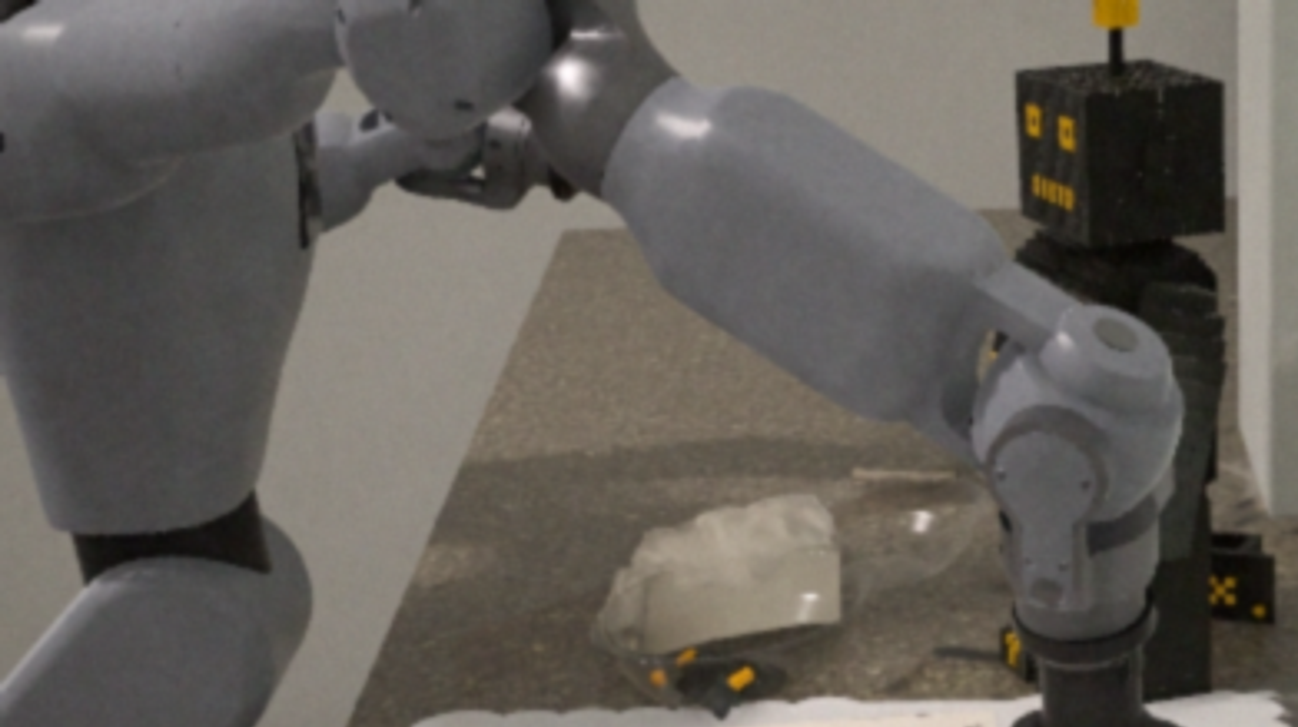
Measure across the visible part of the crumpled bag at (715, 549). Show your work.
True span ≈ 14.9 cm
Edge pixels: (631, 563), (836, 531)
Span in pixels = √((836 − 631)² + (563 − 531)²) = 207 px
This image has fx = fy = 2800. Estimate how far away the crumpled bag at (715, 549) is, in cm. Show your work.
Distance = focal length × true span ÷ span in pixels = 2800 × 14.9 ÷ 207 = 201.5 cm
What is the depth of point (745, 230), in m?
1.286
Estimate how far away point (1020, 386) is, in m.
1.256
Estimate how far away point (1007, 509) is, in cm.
126.5
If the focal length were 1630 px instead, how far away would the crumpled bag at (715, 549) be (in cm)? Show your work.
Distance = focal length × true span ÷ span in pixels = 1630 × 14.9 ÷ 207 = 117.3 cm
